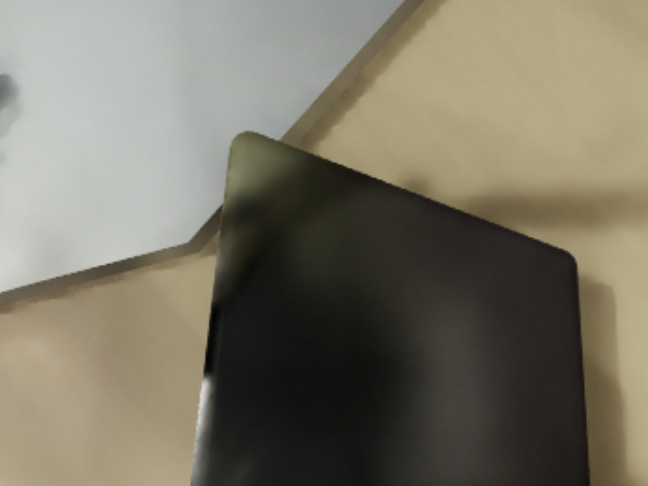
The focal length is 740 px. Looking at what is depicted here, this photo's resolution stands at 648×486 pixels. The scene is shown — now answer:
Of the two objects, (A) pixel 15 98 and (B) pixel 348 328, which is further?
(A) pixel 15 98

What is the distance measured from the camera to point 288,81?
0.604 ft

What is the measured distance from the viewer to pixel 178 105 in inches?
7.26

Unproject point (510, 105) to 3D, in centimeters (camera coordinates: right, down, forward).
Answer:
(4.8, -3.5, 19.3)

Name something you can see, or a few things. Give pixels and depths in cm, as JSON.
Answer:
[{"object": "black block", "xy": [348, 477], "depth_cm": 13.4}]

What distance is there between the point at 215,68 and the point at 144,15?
22mm

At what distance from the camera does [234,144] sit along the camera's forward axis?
0.485 ft

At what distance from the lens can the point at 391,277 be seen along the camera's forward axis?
0.461ft

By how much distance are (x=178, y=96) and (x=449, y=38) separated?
0.231 feet

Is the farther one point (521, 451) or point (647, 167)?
point (647, 167)

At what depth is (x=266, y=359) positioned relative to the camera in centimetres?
13.9

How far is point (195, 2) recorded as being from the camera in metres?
0.19

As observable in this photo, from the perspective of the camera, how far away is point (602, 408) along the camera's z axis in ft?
0.58

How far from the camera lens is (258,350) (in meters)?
0.14

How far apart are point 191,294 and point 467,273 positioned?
7.7 cm

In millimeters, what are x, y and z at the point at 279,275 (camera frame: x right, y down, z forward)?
(-8, 6, 142)
